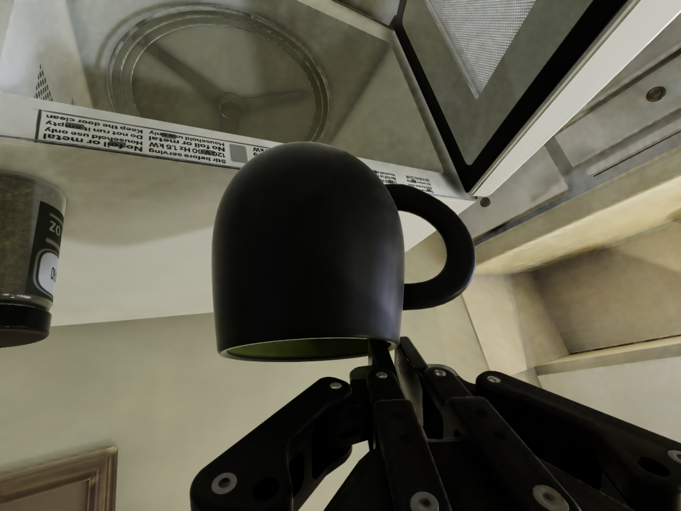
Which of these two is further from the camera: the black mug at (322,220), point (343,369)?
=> point (343,369)
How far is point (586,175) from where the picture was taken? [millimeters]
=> 845
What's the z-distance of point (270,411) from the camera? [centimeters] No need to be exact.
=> 60
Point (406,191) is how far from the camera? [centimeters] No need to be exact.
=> 18
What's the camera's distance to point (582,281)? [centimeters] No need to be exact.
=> 126
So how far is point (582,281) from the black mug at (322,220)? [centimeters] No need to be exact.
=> 151
